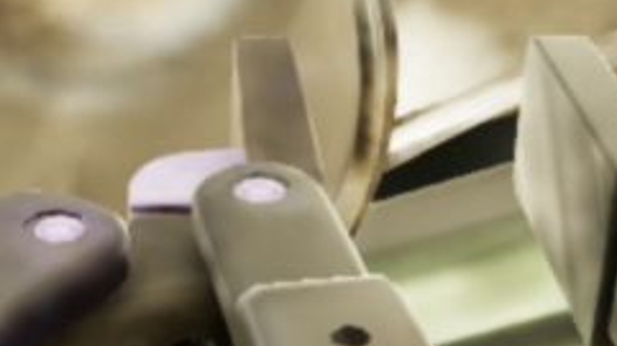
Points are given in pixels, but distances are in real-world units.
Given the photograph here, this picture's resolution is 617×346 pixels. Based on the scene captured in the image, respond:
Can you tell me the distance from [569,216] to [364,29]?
0.103 feet

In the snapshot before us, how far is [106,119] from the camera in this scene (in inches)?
9.64

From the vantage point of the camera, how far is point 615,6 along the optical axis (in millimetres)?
244

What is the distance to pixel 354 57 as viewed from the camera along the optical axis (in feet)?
0.567

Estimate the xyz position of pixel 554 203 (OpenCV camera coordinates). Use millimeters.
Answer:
(28, 3, 160)

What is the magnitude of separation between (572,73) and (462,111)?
92 mm

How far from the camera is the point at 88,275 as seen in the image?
11.4cm

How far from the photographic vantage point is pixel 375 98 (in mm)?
166

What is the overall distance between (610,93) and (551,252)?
0.020 metres

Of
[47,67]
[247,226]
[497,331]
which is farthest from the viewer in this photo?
[47,67]

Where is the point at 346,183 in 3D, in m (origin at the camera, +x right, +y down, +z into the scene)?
(0.005, 0.001, 0.172)

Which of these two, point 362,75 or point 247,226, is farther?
point 362,75

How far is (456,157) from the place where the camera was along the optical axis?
26.8cm

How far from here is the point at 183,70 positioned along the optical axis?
0.247m

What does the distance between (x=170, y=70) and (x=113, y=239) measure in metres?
0.132

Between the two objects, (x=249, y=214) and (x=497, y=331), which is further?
(x=497, y=331)

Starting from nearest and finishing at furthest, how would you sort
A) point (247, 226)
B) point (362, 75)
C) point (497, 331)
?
1. point (247, 226)
2. point (362, 75)
3. point (497, 331)

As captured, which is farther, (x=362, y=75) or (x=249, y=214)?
(x=362, y=75)

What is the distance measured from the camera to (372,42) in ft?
0.534

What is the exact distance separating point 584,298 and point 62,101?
0.410 feet

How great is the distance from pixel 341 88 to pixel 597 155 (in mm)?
48

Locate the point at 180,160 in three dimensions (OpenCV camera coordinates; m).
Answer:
(-0.013, -0.001, 0.142)

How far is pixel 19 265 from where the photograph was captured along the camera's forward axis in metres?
0.113
